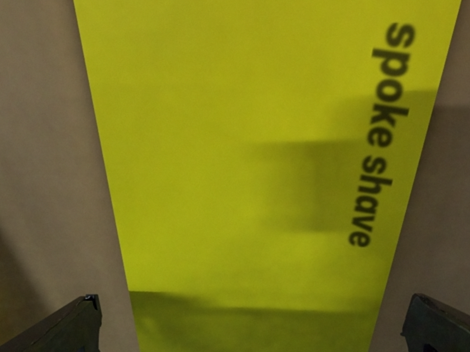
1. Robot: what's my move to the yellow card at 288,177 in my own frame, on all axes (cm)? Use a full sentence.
Relative to the gripper's fingertips, the yellow card at 288,177 is positioned 0.8 centimetres right, 4.0 centimetres up and 0.6 centimetres forward.
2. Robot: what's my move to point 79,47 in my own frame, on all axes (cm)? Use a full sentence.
Relative to the gripper's fingertips, point 79,47 is positioned 4.2 centimetres left, 6.8 centimetres up and 1.8 centimetres forward.
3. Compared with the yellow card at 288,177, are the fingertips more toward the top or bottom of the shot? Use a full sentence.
The fingertips are nearer the bottom of the shot than the yellow card at 288,177.
